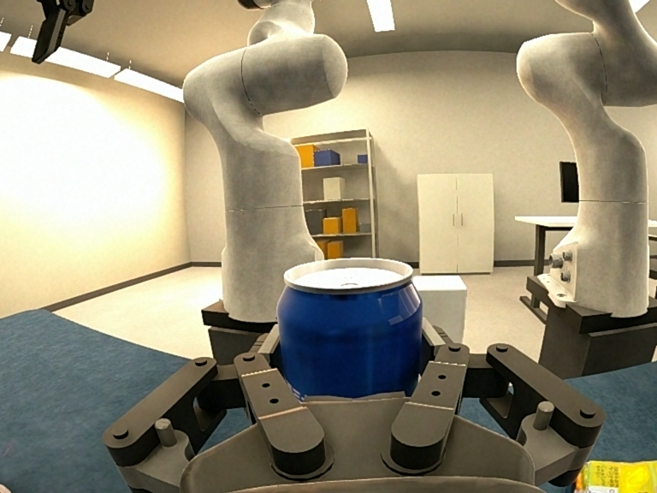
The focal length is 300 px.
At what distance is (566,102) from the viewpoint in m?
0.269

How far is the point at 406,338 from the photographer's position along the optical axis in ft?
0.348

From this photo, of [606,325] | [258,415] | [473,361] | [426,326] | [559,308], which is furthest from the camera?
[559,308]

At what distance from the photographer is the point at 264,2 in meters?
0.469

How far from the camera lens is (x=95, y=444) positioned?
0.453 feet

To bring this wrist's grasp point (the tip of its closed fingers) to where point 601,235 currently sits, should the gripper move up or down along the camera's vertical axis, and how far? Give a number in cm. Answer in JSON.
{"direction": "up", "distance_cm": 6.2}

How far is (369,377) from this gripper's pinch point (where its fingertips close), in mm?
49

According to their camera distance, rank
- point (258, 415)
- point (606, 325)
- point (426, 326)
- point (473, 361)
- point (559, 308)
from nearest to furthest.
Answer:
point (258, 415) → point (473, 361) → point (426, 326) → point (606, 325) → point (559, 308)

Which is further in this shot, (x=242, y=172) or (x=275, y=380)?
(x=242, y=172)

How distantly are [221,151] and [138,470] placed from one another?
1.242 feet

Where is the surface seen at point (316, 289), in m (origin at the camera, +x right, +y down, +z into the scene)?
(-0.004, 0.015, 0.104)

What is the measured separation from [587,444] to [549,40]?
0.452m

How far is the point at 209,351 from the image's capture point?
1.773 metres

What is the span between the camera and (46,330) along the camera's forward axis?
1.049 feet

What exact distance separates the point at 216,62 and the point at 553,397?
0.468 meters

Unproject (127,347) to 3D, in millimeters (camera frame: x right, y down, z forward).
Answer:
(-253, 128, 304)

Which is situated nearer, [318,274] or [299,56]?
[318,274]

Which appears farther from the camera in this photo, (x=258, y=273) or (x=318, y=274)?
(x=258, y=273)

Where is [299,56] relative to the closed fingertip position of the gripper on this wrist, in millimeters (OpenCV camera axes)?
(-47, -283, 166)

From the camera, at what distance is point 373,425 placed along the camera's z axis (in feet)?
0.221

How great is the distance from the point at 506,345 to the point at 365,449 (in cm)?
7.1

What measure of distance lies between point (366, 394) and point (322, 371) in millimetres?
19

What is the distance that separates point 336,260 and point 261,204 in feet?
0.743

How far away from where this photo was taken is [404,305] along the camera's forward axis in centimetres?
10.7

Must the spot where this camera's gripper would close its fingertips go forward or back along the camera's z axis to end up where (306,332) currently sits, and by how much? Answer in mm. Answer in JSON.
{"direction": "back", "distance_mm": 46}

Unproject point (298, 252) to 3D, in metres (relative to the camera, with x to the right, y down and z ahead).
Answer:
(-0.039, 0.008, 0.379)

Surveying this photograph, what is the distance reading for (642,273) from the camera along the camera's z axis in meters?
0.227
